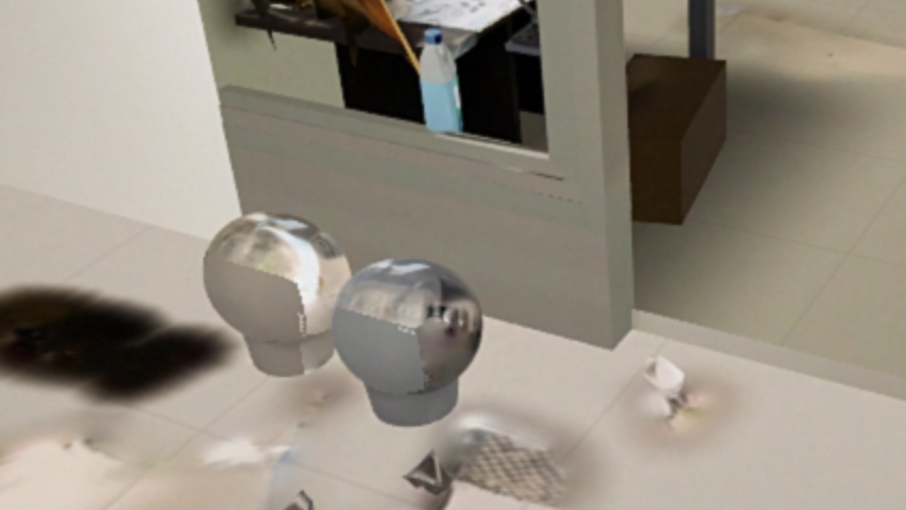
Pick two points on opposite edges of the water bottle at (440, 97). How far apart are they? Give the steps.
Real size ≈ 15.3 cm
Opposite edges: (434, 45), (445, 130)
Size in pixels = √((445 - 434)² + (130 - 45)²) = 86 px
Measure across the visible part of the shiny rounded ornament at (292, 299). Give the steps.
Real size ≈ 30.0 cm
Opposite edges: (235, 220), (332, 355)
Size in pixels = √((332 - 235)² + (355 - 220)²) = 166 px
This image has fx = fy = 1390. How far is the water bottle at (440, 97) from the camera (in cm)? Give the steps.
Distance from the camera = focal length × real size / size in pixels = 1390 × 15.3 / 86 = 247.3 cm
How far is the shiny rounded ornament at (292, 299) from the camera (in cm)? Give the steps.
Distance from the camera = focal length × real size / size in pixels = 1390 × 30.0 / 166 = 251.2 cm
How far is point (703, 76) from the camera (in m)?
2.95
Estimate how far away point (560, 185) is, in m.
2.39
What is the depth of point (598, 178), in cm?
234.1
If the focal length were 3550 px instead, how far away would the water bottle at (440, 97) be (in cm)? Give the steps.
Distance from the camera = focal length × real size / size in pixels = 3550 × 15.3 / 86 = 631.6 cm
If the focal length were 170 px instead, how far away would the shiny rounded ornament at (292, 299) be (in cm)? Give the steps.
Distance from the camera = focal length × real size / size in pixels = 170 × 30.0 / 166 = 30.7 cm
